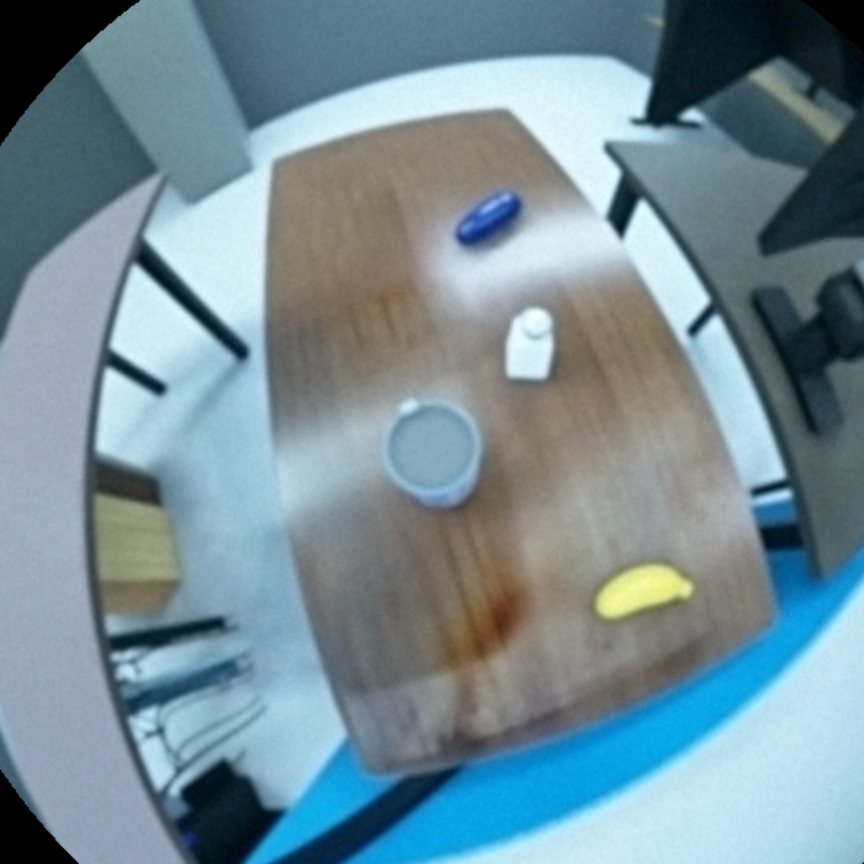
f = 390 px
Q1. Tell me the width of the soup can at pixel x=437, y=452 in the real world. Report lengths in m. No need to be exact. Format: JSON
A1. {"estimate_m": 0.07}

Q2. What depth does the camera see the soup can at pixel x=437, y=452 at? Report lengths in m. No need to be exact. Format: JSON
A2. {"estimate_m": 0.27}

